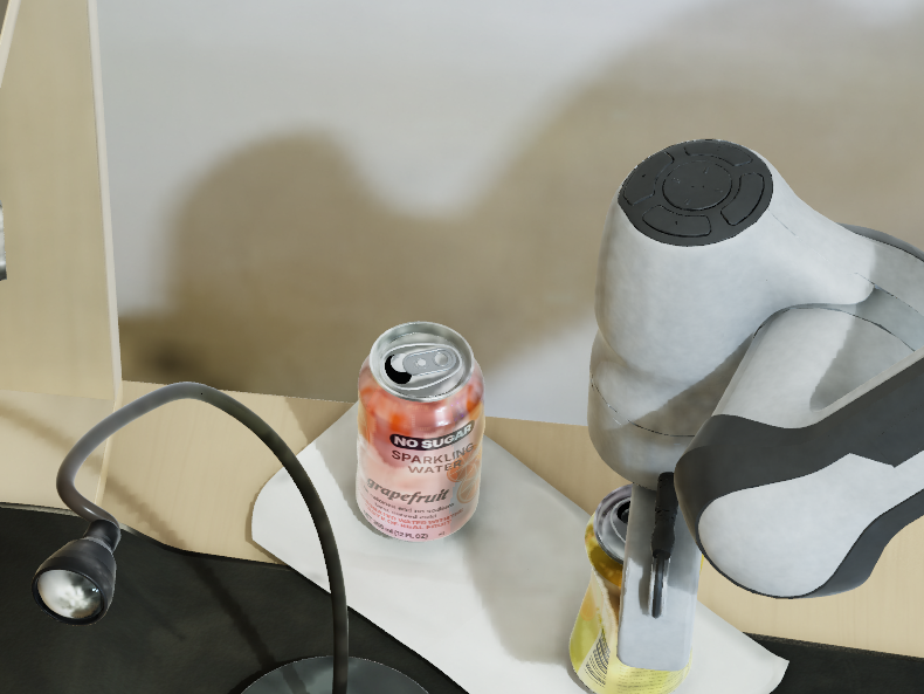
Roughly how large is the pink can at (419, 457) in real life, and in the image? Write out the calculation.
Actual size: about 12.3 cm
Edges: (418, 542), (422, 322)
Size in the image = sqrt((422 - 418)^2 + (542 - 322)^2) = 220 px
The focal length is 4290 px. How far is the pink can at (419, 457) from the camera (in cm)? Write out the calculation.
Depth = focal length * actual size / size in the image = 4290 * 12.3 / 220 = 239.8 cm
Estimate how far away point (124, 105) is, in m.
2.666
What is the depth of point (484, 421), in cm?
225.5
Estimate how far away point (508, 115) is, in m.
2.644
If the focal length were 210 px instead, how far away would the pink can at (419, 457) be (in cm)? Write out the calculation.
Depth = focal length * actual size / size in the image = 210 * 12.3 / 220 = 11.7 cm
